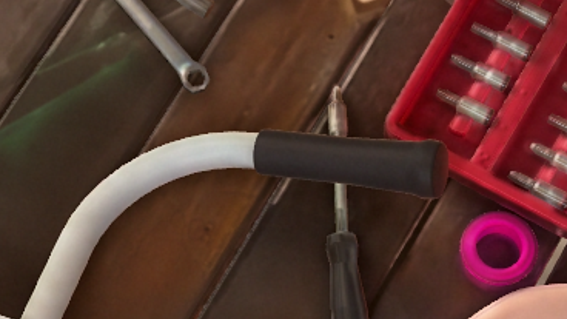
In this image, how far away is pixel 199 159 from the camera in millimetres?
1369

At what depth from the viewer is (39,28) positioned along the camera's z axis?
1418mm

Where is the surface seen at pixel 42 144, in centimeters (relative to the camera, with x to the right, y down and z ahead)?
(-13.6, -0.9, 139.3)

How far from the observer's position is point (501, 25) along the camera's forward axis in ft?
4.647

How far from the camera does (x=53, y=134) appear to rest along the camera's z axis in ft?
4.577

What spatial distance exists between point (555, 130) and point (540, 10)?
71mm

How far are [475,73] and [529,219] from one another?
88 millimetres

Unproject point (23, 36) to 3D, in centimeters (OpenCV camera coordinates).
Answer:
(-14.9, -7.1, 141.6)

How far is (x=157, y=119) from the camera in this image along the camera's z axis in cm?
140.1

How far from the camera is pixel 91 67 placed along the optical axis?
1411 millimetres

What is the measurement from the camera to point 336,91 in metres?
1.401

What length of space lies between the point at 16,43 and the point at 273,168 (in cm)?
17.4

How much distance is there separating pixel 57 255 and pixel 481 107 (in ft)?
0.827

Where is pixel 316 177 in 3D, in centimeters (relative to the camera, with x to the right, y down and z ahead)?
(1.8, 1.0, 135.2)

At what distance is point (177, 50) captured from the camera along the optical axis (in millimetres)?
1411

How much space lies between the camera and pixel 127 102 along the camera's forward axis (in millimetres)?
1404

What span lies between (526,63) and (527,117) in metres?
0.033
